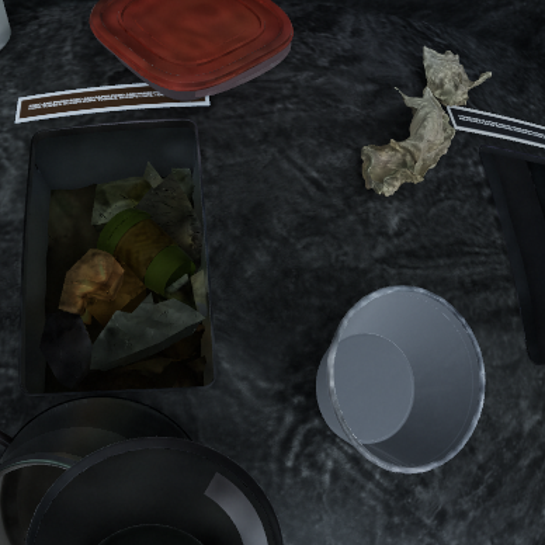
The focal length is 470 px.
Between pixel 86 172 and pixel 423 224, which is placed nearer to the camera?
pixel 423 224

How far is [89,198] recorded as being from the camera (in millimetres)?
674

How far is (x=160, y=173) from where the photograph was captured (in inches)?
27.07

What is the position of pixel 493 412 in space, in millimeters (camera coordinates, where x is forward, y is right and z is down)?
(374, 201, 112)

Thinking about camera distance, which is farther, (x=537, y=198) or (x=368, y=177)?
(x=537, y=198)

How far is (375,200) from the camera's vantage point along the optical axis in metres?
0.415

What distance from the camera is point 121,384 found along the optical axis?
20.91 inches

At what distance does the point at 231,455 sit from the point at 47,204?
508 millimetres

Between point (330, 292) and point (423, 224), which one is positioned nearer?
point (330, 292)

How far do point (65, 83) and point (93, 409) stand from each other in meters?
0.318

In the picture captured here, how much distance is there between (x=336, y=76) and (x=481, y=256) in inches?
8.86

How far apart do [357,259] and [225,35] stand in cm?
22.7

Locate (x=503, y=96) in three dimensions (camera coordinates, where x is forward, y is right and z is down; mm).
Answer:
(516, 292, -225)

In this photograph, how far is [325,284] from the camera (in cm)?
37.7

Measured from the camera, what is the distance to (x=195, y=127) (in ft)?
1.330

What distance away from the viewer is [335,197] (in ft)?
1.335

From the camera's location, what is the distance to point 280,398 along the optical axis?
33.9cm
